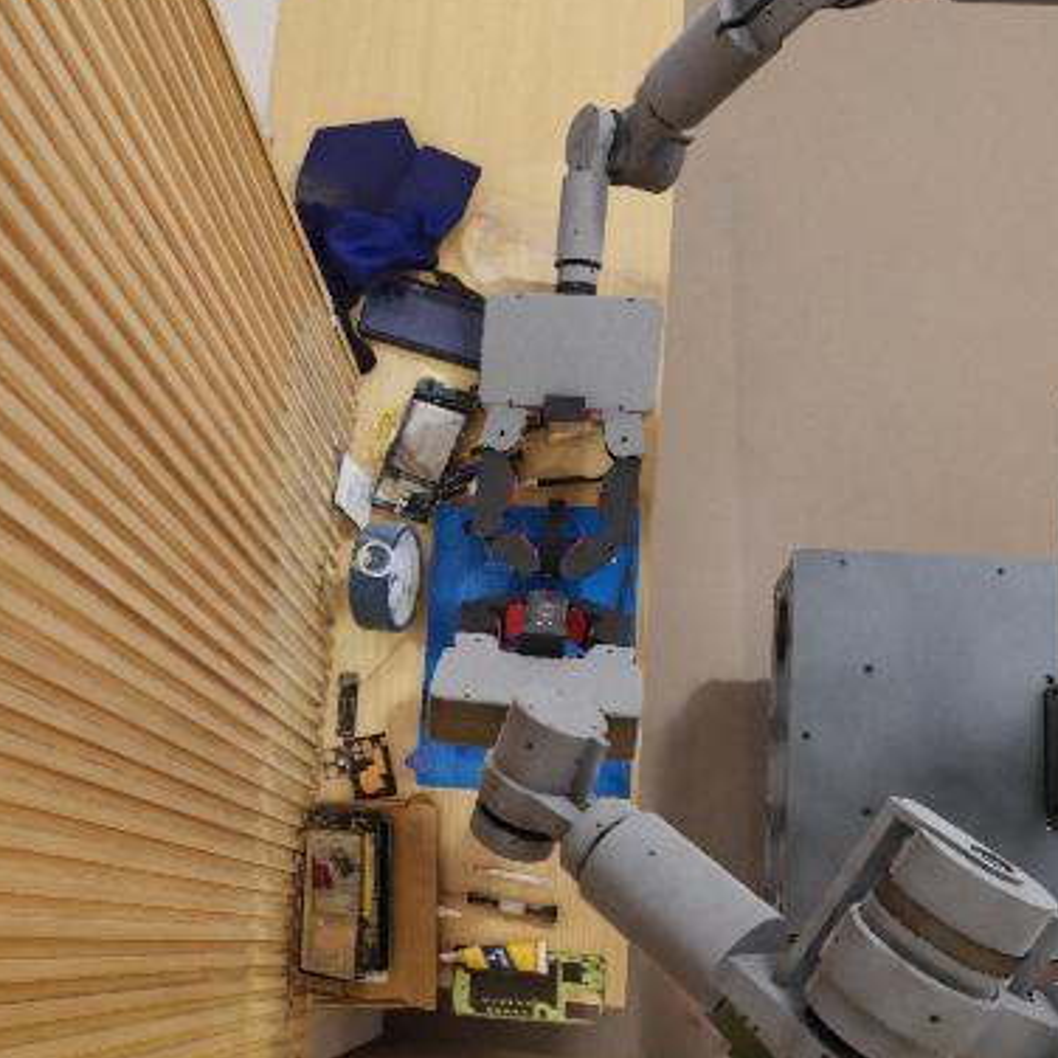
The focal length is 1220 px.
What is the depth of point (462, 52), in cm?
149.7
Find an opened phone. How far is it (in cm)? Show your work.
Position in the image: (440, 420)
Endpoints: (396, 514), (447, 385)
Size in the image = √((447 − 396)² + (514 − 385)²) = 139 px
Physical size ≈ 16.3 cm
Depth = focal length × physical size ÷ size in the image = 1220 × 16.3 ÷ 139 = 143.1 cm
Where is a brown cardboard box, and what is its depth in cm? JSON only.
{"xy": [415, 848], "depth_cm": 127.0}
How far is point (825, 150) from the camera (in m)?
2.20
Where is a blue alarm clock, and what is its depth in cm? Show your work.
Position in the image: (384, 592)
Endpoints: (386, 520), (386, 632)
Size in the image = 632 − 520 = 112 px
Physical size ≈ 11.6 cm
Depth = focal length × physical size ÷ size in the image = 1220 × 11.6 ÷ 112 = 126.4 cm
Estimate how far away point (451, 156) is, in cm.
145.4
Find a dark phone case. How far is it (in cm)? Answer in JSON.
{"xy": [389, 310], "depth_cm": 143.5}
